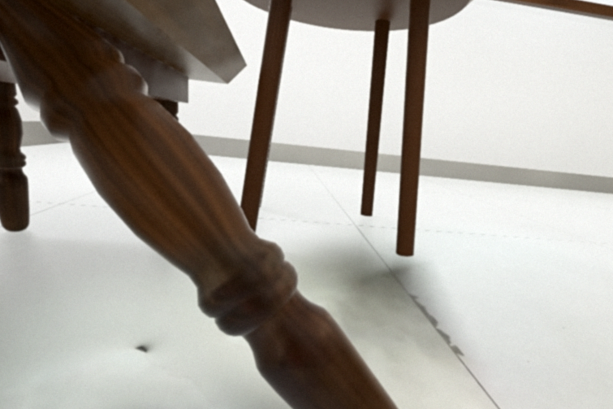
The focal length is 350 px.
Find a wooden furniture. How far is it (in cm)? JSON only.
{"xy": [330, 375], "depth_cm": 16.7}
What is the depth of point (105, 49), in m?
0.155
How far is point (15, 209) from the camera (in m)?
0.505
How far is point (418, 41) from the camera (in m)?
0.532
